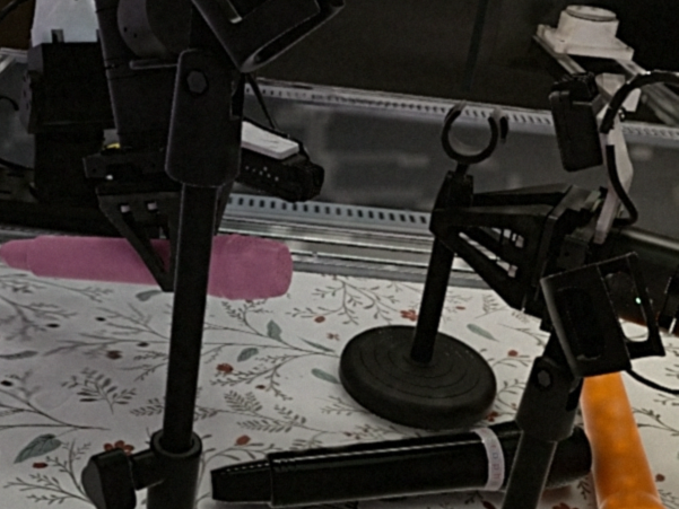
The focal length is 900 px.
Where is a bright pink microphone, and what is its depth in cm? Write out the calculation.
Position in the image: (92, 253)
Endpoints: (77, 279), (80, 237)
Size in the image = √((80 − 77)² + (279 − 237)²) = 42 px
True size ≈ 3.2 cm
Distance from the camera = focal length × true size ÷ size in the image = 900 × 3.2 ÷ 42 = 68.6 cm
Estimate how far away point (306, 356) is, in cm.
68.2
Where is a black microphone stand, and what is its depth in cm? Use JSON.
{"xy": [421, 357], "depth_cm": 64.3}
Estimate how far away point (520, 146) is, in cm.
115.3
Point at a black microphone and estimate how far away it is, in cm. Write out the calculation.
Position in the image: (482, 458)
Endpoints: (363, 442), (370, 498)
Size in the image = √((370 − 363)² + (498 − 442)²) = 56 px
True size ≈ 3.3 cm
Distance from the camera = focal length × true size ÷ size in the image = 900 × 3.3 ÷ 56 = 53.0 cm
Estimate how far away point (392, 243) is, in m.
0.870
